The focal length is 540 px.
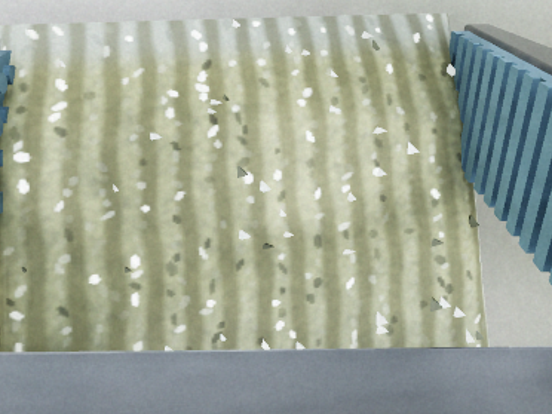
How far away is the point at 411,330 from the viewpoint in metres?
0.094

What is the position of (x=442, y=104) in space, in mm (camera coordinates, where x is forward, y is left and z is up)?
(95, -29, 19)

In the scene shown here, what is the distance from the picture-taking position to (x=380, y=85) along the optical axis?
0.094m

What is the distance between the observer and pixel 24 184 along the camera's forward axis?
7.8 centimetres

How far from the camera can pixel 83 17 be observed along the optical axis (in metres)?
0.126

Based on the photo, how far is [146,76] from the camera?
85 mm

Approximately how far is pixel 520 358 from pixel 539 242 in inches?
2.03

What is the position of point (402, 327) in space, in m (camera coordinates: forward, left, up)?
(0.094, -0.022, -0.020)

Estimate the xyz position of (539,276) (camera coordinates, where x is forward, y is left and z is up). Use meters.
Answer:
(0.149, -0.071, -0.018)

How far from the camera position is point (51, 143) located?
0.258 ft

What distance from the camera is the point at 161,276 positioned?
3.28 inches

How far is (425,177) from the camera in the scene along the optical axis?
0.307 ft

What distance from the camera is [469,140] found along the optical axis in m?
0.093
